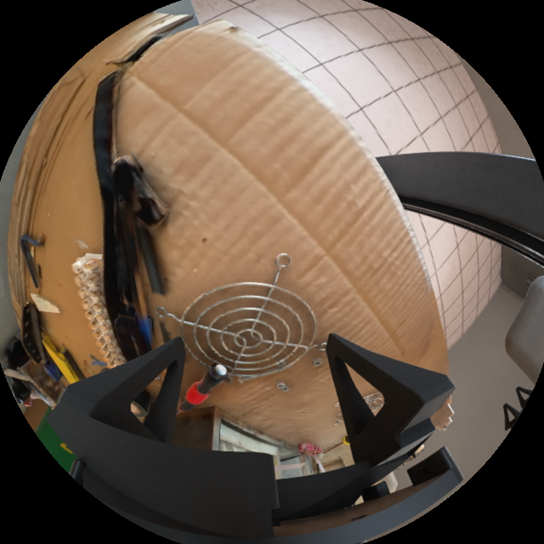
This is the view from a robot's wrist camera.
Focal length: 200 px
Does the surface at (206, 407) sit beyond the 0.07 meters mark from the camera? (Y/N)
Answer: Y
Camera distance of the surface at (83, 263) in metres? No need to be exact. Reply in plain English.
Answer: The depth at the surface at (83, 263) is 0.08 meters.
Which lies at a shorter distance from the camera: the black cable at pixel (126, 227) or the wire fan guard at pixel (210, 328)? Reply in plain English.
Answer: Of the black cable at pixel (126, 227) and the wire fan guard at pixel (210, 328), the one in front from the camera's view is the black cable.
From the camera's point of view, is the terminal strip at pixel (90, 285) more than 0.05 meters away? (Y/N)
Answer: Y
